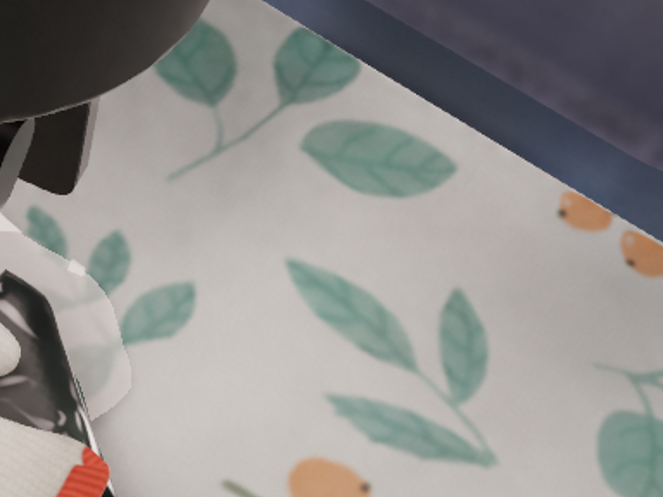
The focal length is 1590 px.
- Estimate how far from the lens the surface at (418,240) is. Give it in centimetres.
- about 46.4 cm
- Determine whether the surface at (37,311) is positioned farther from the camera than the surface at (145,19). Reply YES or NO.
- YES
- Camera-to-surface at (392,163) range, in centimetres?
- about 47.7 cm
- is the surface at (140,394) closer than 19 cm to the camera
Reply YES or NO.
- NO
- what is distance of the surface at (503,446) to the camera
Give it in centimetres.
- about 43.3 cm
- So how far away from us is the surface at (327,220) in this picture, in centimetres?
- about 46.1 cm
